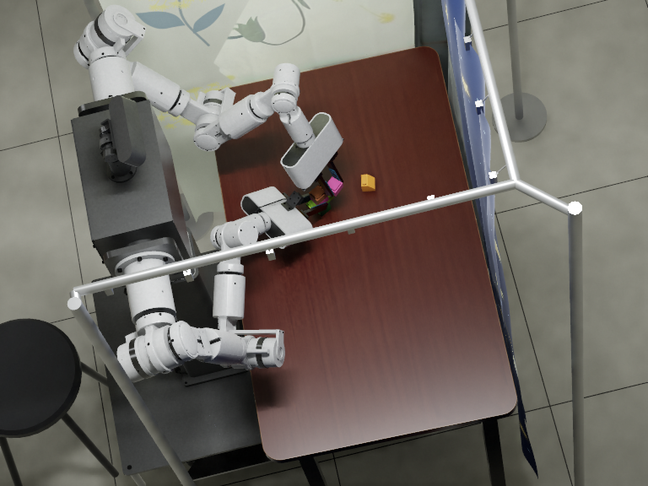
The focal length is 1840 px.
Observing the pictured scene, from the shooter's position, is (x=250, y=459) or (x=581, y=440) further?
(x=250, y=459)

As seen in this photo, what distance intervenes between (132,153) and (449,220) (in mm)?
974

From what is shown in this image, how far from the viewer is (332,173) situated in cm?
435.2

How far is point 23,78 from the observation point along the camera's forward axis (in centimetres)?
564.3

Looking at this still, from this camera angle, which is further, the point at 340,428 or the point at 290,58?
the point at 290,58

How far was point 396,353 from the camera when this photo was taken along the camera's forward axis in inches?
168.85

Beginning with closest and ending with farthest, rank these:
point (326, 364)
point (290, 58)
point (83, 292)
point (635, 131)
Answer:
point (83, 292) < point (326, 364) < point (290, 58) < point (635, 131)

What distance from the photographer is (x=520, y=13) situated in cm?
551.4

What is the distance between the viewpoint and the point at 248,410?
15.669 ft

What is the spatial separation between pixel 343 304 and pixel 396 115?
519mm

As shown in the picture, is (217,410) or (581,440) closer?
(581,440)

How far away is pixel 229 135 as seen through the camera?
424.2 cm

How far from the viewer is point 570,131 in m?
5.323

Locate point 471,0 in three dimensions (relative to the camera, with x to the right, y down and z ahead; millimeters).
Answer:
(261, -430, 3263)

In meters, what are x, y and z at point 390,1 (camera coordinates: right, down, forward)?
(0.160, -0.584, 4.454)

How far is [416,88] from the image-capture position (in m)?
4.585

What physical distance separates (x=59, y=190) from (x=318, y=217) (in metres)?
1.260

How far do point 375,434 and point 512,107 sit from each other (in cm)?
148.7

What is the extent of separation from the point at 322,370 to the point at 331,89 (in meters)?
0.756

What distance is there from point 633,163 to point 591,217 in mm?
207

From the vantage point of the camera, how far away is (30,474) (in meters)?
5.085

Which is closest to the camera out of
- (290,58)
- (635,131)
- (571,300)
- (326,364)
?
(571,300)

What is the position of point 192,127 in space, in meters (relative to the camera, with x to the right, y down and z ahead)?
(-0.341, -0.299, 4.790)
